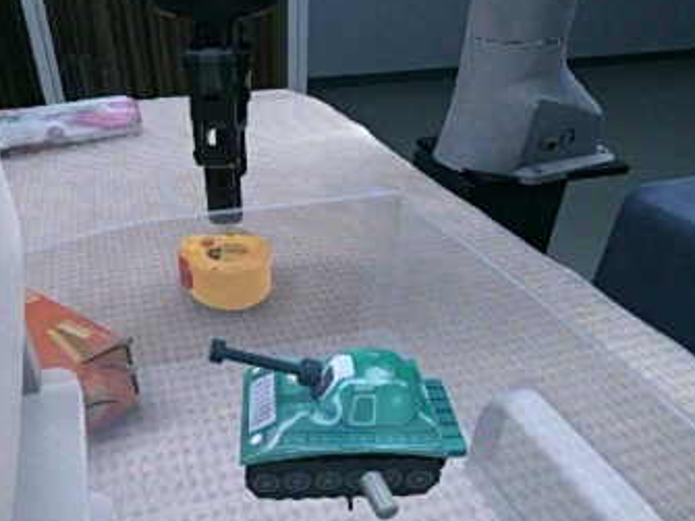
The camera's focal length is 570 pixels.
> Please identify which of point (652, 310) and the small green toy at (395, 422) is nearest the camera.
The small green toy at (395, 422)
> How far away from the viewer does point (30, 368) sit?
About 156 mm
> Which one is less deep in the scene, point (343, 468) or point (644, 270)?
Point (343, 468)
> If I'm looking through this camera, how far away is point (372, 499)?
About 121 mm
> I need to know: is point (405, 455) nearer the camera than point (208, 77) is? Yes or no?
Yes
